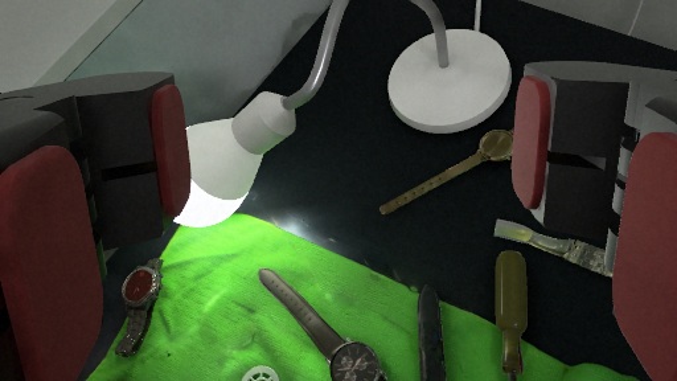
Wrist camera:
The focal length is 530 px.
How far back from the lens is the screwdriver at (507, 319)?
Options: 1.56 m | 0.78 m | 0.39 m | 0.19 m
0.39 m
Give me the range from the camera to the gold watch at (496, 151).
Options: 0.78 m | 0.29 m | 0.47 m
0.47 m
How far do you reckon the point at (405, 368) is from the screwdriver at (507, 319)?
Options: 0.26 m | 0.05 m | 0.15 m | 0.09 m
0.09 m
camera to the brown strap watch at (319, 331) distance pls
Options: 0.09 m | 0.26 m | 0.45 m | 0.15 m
0.45 m
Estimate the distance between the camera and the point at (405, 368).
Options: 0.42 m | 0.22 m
0.42 m
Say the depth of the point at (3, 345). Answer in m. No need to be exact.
0.07 m
